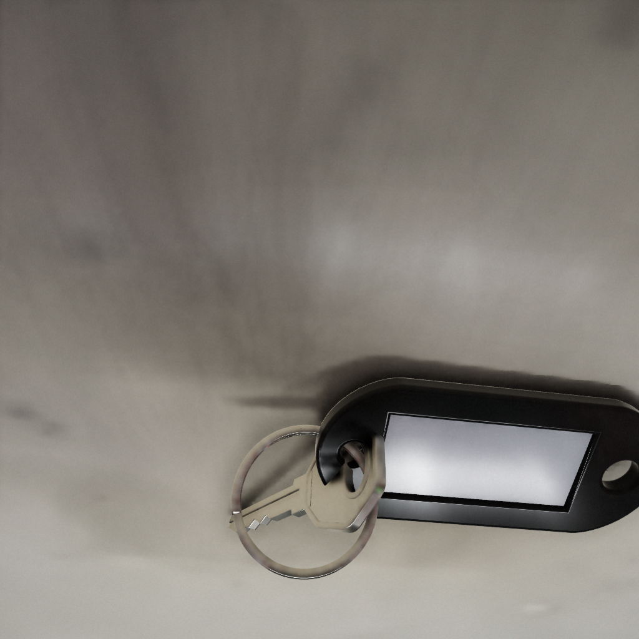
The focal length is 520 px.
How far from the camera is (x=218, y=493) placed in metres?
0.09

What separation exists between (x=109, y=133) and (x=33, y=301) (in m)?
0.03

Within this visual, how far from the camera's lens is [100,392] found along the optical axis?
0.07 m

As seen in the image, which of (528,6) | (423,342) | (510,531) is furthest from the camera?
(510,531)

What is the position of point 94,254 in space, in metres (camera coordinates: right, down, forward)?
(-0.026, -0.008, 0.061)

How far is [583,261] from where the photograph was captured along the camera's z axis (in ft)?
0.20

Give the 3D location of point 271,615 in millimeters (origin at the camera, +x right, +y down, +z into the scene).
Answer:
(-10, 63, 111)

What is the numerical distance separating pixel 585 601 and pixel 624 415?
59mm

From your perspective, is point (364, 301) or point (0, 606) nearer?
point (364, 301)

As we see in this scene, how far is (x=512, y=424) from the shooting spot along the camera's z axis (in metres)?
0.07

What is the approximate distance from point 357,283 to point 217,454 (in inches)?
1.47

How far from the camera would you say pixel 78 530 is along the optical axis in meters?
0.09

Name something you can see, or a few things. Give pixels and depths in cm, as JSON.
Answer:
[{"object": "keys", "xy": [465, 467], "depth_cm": 7.3}]

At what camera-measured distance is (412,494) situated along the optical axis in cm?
7.5

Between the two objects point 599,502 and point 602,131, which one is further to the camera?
point 599,502

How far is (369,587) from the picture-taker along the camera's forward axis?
10.4 cm

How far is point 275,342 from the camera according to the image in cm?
6.8

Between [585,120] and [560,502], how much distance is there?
0.177ft
